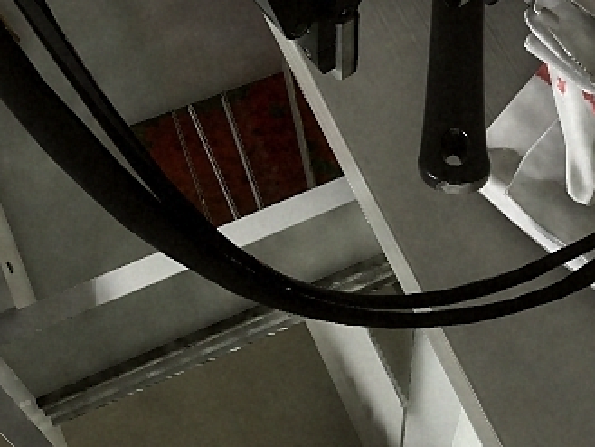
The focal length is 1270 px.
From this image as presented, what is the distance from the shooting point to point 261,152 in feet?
2.704

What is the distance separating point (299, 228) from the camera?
701 mm

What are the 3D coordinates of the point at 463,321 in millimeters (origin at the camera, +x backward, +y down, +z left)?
(-334, 26, -44)

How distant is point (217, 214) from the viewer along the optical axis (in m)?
0.810

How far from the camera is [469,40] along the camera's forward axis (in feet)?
1.803

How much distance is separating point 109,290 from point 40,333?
0.141ft

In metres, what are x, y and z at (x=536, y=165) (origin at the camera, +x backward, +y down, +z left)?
(-0.610, -0.028, -0.115)

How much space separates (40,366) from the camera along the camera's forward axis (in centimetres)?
71.7

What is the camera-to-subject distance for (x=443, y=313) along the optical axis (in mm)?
332

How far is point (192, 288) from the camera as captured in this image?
0.711 meters

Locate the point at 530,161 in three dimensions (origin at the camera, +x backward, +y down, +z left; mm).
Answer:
(-610, -30, -113)

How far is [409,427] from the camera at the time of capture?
1.032 meters

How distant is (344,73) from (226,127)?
390mm

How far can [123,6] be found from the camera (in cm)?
89.0
